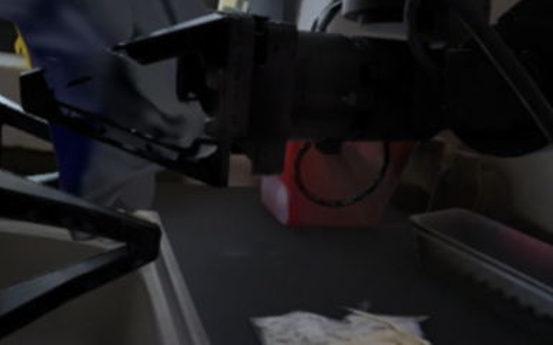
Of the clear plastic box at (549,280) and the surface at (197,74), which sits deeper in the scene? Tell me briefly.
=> That would be the clear plastic box at (549,280).
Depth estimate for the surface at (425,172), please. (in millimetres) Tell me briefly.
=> It's 764 mm away.
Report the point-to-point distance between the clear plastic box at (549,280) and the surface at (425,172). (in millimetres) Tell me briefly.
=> About 244 mm, straight-line.
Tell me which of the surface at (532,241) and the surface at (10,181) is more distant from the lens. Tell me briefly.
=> Farther: the surface at (532,241)
